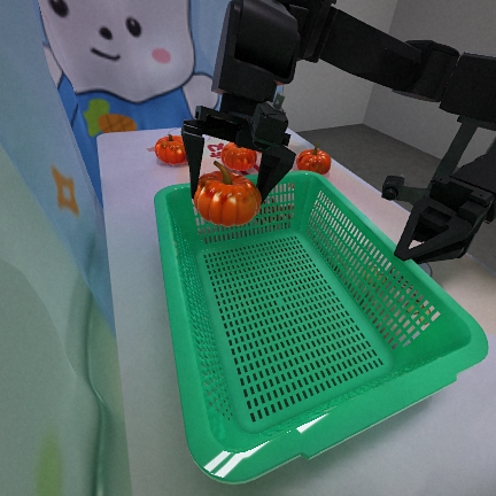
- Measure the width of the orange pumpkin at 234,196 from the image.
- approximately 3.0 inches
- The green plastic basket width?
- approximately 10.5 inches
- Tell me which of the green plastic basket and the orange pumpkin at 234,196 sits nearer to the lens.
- the green plastic basket
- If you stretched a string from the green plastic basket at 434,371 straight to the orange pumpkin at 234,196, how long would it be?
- approximately 9.9 inches
